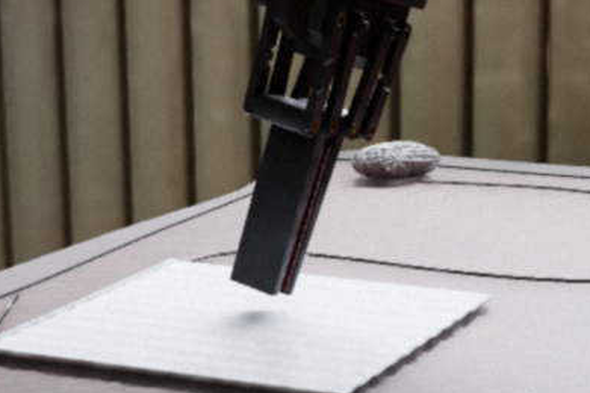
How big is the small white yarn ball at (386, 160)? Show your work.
True size: about 5.4 cm
Endpoints: (352, 160), (439, 160)
Size in the image = 439 - 352 = 87 px
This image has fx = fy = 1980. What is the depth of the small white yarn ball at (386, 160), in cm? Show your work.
Distance from the camera = focal length * true size / size in the image = 1980 * 5.4 / 87 = 122.9 cm
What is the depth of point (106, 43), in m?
1.53
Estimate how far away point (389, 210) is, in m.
1.12
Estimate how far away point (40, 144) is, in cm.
157.9
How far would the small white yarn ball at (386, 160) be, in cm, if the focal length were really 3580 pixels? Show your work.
Distance from the camera = focal length * true size / size in the image = 3580 * 5.4 / 87 = 222.2 cm
